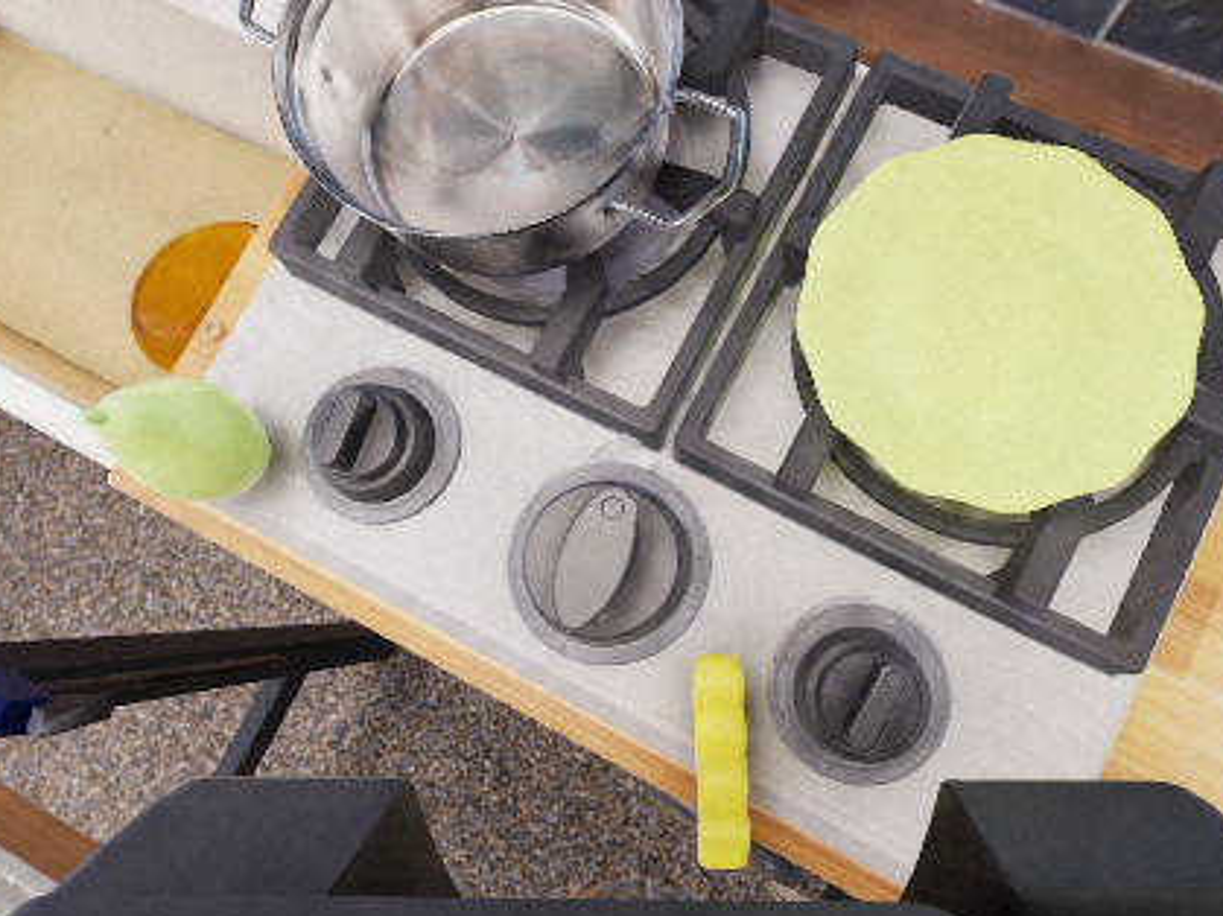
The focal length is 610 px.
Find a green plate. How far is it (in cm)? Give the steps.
Location: (1017, 322)
Edge pixels: (854, 192), (1148, 452)
Span in the image = sqrt((1148 - 854)^2 + (452 - 192)^2) = 392 px
Actual span: about 9.5 cm
Distance = focal length * actual span / span in the image = 610 * 9.5 / 392 = 14.8 cm
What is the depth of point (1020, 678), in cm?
16.6
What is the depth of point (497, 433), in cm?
18.4
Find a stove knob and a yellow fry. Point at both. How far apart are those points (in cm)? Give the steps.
Stove knob: pixel (582, 541), depth: about 15.6 cm
Yellow fry: pixel (716, 672), depth: about 16.0 cm
Gap in the image plane: about 4.9 cm
Depth gap = 16.0 - 15.6 = 0.4 cm
Total distance = sqrt(gap in the image plane^2 + depth gap^2) = sqrt(4.9^2 + 0.4^2) = 4.9 cm
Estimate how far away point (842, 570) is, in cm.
17.3
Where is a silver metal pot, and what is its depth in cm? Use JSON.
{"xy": [503, 91], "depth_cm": 17.4}
